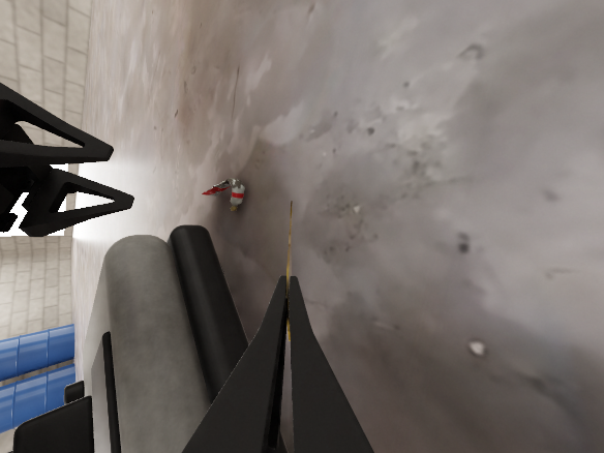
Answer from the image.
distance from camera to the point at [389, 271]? That's 23.7 centimeters.
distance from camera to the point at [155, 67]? That's 78.1 centimeters.
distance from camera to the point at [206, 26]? That's 51.7 centimeters.
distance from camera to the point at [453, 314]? That's 20.0 centimeters.
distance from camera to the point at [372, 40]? That's 24.7 centimeters.
